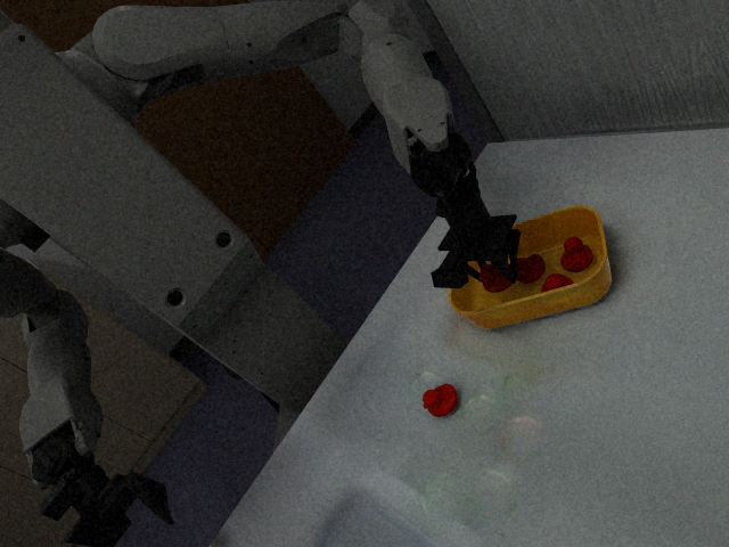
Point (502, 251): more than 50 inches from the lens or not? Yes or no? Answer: no
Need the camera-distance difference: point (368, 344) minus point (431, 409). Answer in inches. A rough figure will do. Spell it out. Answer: eight inches
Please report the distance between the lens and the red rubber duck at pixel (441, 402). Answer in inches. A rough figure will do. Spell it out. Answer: thirty-one inches
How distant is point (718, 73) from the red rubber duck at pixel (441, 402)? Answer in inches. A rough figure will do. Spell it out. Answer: twenty-six inches
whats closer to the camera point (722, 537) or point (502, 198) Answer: point (722, 537)
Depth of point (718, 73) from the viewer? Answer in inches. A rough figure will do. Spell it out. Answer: thirty-three inches
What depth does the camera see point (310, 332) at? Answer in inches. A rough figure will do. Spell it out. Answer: forty-two inches
